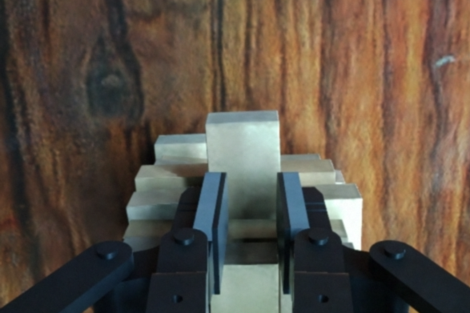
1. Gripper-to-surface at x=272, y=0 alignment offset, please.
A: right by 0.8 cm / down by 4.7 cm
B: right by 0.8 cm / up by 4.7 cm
B
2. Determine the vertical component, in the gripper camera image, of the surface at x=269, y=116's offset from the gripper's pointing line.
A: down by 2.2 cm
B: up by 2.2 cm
B
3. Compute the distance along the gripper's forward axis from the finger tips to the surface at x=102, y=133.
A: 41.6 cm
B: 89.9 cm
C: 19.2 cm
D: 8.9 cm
D
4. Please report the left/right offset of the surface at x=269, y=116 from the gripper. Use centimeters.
Right by 0.6 cm
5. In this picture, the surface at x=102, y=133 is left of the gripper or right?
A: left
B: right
A
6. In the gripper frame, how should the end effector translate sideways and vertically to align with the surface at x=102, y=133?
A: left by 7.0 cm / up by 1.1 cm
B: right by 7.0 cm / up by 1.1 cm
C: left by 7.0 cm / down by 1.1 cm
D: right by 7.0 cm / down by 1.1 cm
C
